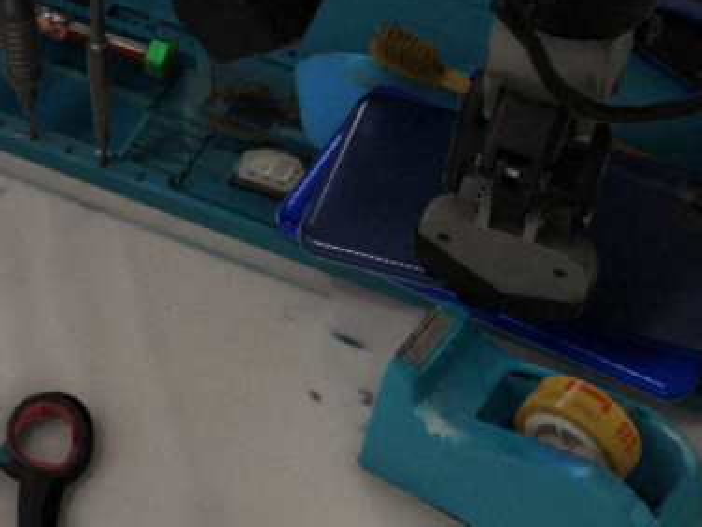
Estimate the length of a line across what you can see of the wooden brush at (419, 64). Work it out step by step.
Actual size ~ 1.6 cm
Edge pixels: (410, 80), (433, 42)
Apparent size = sqrt((433 - 410)**2 + (80 - 42)**2) = 44 px
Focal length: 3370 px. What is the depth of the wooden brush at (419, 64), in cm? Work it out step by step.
Depth = focal length * actual size / apparent size = 3370 * 1.6 / 44 = 122.5 cm
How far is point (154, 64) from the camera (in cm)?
125.1
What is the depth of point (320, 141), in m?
1.23
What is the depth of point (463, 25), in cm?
128.0
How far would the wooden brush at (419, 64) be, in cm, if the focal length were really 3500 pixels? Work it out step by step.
Depth = focal length * actual size / apparent size = 3500 * 1.6 / 44 = 127.3 cm
